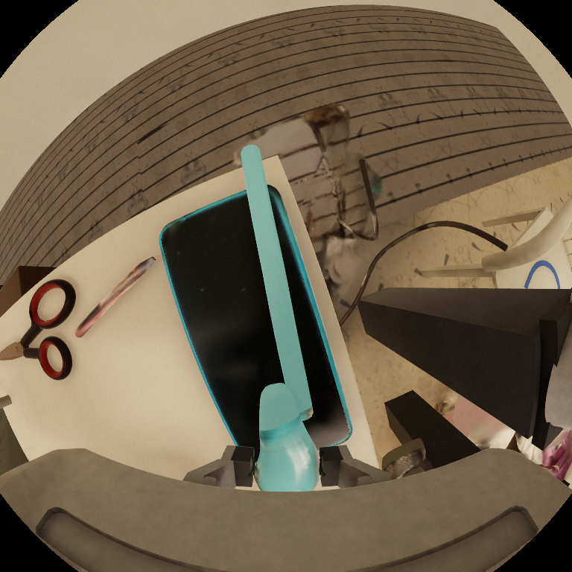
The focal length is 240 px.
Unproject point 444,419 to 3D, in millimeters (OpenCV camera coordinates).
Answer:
(535, 452, 613)

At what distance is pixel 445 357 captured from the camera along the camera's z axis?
0.340 metres

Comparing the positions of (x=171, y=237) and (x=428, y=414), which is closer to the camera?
(x=171, y=237)

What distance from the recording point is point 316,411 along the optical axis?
131mm

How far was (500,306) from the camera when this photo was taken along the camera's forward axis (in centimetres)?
25.1

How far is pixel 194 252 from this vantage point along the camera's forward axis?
0.134 meters

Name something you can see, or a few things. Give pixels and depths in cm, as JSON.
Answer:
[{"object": "scissors", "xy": [39, 353], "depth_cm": 14.3}, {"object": "pen", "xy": [126, 283], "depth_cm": 14.3}]

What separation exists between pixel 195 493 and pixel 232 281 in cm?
10.5

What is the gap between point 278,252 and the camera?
0.109 meters

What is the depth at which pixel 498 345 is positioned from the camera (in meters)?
0.203

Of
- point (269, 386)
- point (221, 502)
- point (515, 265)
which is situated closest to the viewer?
point (221, 502)

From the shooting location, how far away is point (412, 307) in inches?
18.33

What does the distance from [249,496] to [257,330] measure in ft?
0.284

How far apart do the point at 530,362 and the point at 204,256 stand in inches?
12.33

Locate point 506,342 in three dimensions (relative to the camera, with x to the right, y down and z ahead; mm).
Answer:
(247, 63, 188)

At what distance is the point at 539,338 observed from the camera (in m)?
0.142

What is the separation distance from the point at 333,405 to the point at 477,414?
0.984 m

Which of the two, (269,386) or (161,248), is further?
(161,248)
